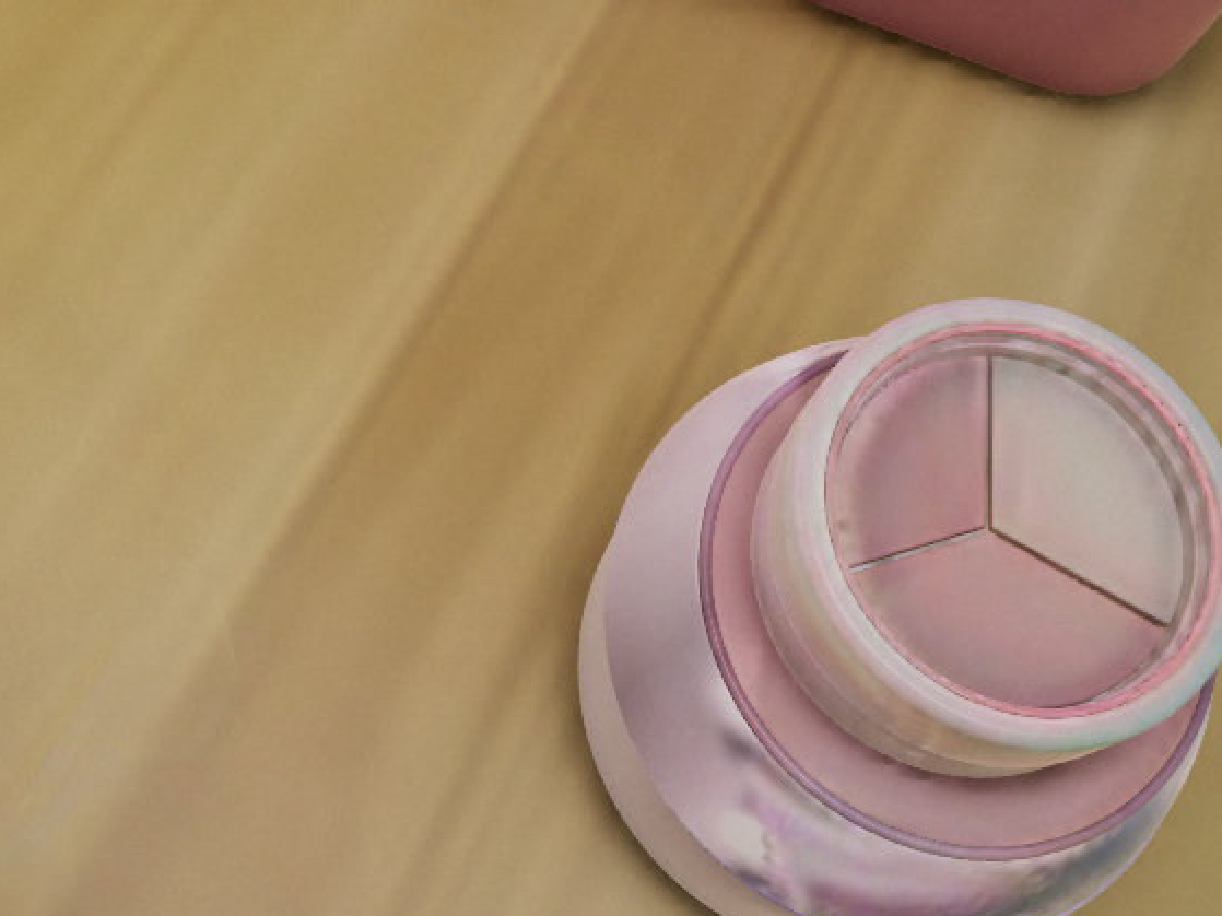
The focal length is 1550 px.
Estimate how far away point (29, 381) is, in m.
0.214
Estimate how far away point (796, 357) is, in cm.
18.7
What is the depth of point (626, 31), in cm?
24.8
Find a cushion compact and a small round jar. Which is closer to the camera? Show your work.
Cushion compact: pixel (696, 858), depth ≈ 18.4 cm
Small round jar: pixel (987, 545), depth ≈ 15.5 cm
Comparison: 15.5 < 18.4
Closer to the camera: small round jar
